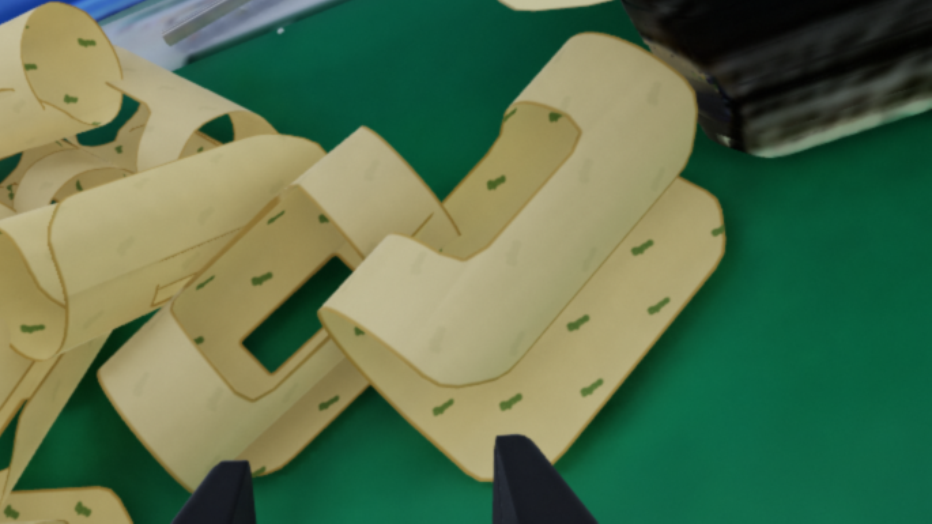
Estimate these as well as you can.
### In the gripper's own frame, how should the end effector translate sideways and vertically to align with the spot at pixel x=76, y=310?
left by 6.9 cm, down by 8.1 cm

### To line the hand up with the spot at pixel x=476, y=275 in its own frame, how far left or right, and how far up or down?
right by 2.2 cm, down by 6.1 cm

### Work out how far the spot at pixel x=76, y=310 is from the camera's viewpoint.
about 27.5 cm

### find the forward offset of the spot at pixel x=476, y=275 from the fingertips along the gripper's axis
about 12.5 cm

